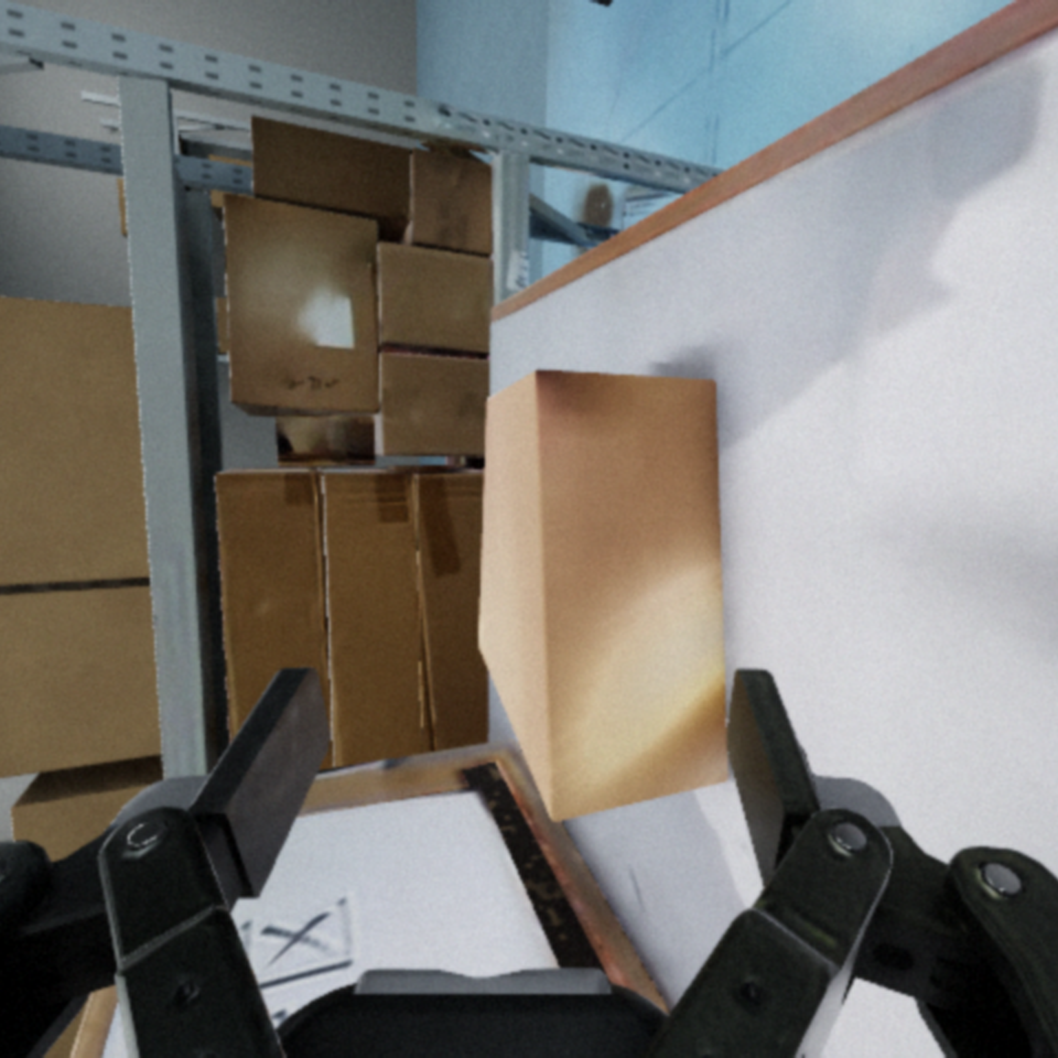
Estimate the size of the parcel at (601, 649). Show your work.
Real size ≈ 17.7 cm
Edge pixels: (593, 372), (606, 808)
Apparent size = sqrt((606 - 593)^2 + (808 - 372)^2) = 436 px
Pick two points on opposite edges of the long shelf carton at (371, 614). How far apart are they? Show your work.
Real size ≈ 13.5 cm
Edge pixels: (328, 617), (418, 612)
Apparent size = sqrt((418 - 328)^2 + (617 - 612)^2) = 90 px
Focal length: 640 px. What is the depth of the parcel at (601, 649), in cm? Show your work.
Distance = focal length * real size / apparent size = 640 * 17.7 / 436 = 26.0 cm
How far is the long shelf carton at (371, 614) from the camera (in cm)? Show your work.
Distance = focal length * real size / apparent size = 640 * 13.5 / 90 = 96.0 cm
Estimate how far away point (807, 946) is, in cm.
7.4
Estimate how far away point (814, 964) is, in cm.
7.1
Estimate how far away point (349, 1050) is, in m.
0.069
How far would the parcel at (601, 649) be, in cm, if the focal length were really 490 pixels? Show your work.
Distance = focal length * real size / apparent size = 490 * 17.7 / 436 = 19.9 cm
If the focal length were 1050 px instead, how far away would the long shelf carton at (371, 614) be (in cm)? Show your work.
Distance = focal length * real size / apparent size = 1050 * 13.5 / 90 = 157.5 cm
